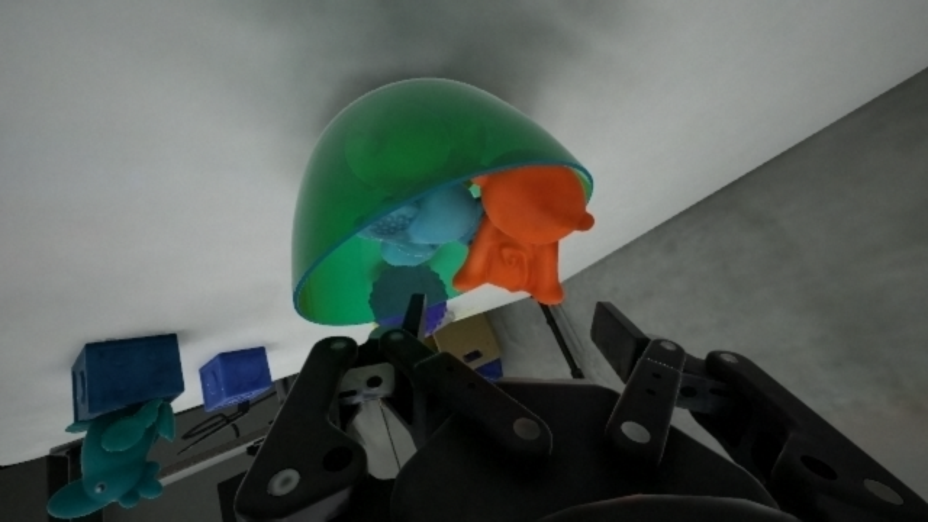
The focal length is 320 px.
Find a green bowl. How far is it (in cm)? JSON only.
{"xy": [347, 186], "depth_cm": 10.3}
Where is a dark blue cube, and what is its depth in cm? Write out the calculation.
Location: (109, 370)
Edges: (120, 339), (129, 405)
Apparent size = √((129 − 120)² + (405 − 339)²) = 67 px
Physical size ≈ 5.3 cm
Depth = focal length × physical size / apparent size = 320 × 5.3 / 67 = 25.3 cm
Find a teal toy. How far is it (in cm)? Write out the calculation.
Location: (123, 450)
Edges: (99, 416), (121, 505)
Apparent size = √((121 − 99)² + (505 − 416)²) = 92 px
Physical size ≈ 6.7 cm
Depth = focal length × physical size / apparent size = 320 × 6.7 / 92 = 23.3 cm
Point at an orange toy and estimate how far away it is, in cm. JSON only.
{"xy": [550, 192], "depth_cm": 13.6}
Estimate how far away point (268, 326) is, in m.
0.370
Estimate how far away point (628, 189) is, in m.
0.461
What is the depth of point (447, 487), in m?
0.066
